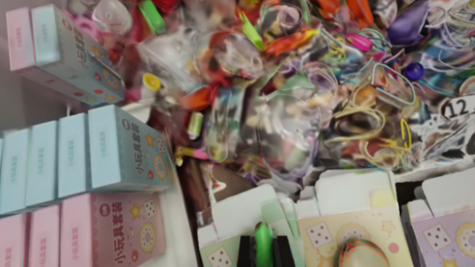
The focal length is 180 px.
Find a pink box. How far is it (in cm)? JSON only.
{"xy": [42, 249], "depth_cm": 12.7}
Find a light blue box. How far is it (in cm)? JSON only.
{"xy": [114, 144], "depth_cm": 14.1}
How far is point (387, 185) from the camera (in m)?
0.161
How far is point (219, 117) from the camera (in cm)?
21.1
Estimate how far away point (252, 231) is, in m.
0.164
